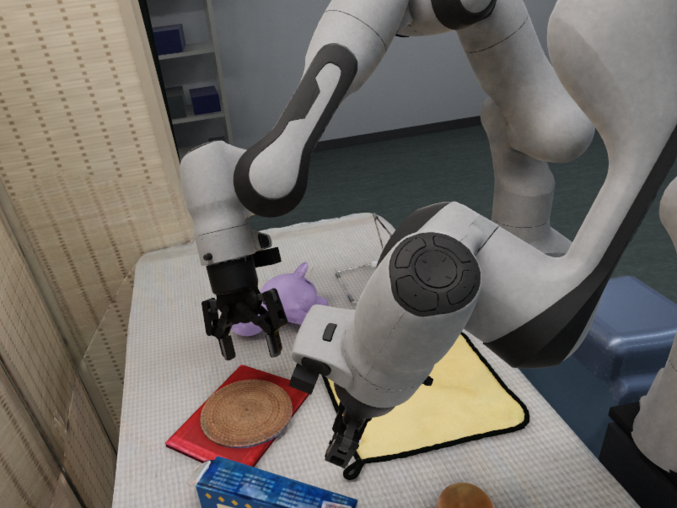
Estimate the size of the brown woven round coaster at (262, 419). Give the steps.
Actual size ≈ 15.6 cm
Opposite edges: (200, 413), (291, 413)
Size in pixels = 291 - 200 = 91 px
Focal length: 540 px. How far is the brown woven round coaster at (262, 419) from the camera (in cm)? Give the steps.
Depth = focal length · actual size / size in pixels = 540 · 15.6 / 91 = 92.6 cm
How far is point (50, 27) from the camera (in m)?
1.241
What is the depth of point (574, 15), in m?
0.416
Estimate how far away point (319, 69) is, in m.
0.735
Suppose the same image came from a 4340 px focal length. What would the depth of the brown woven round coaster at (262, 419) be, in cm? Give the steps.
Depth = focal length · actual size / size in pixels = 4340 · 15.6 / 91 = 744.0 cm
